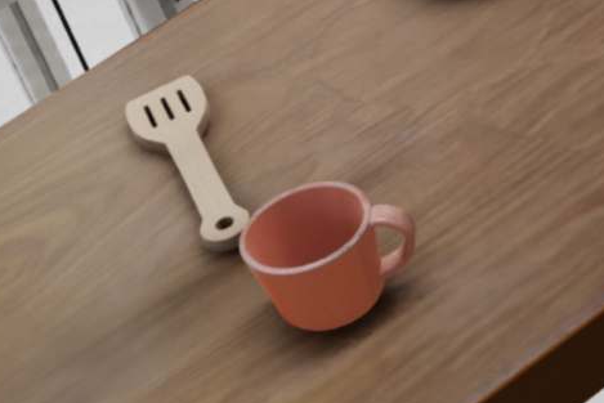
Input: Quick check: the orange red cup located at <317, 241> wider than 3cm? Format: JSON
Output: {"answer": true}
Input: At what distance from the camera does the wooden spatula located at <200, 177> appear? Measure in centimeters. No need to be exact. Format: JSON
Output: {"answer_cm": 96}
